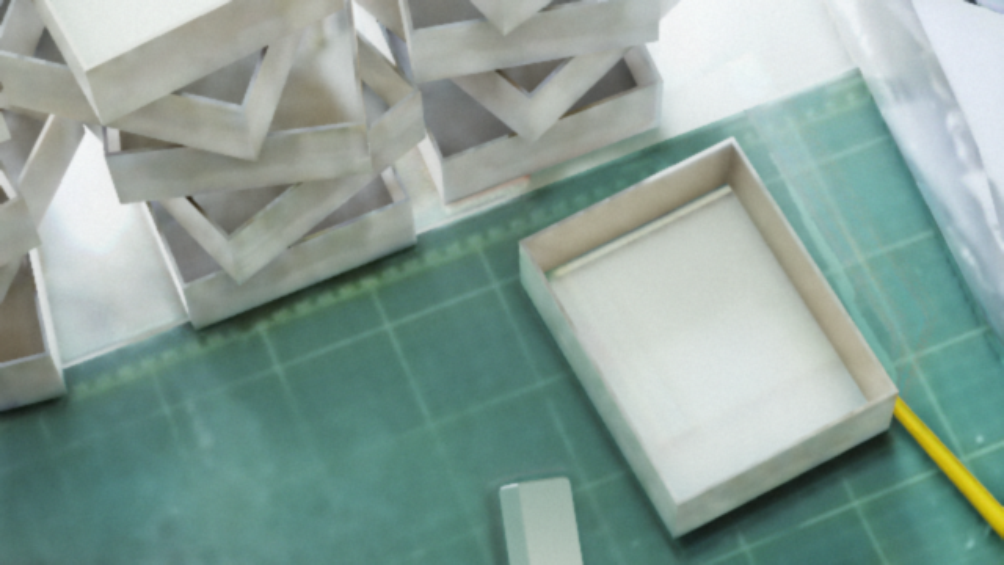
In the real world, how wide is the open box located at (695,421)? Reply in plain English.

About 10.9 cm.

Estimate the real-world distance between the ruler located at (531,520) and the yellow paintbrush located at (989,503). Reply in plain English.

Estimated: 18.8 cm.

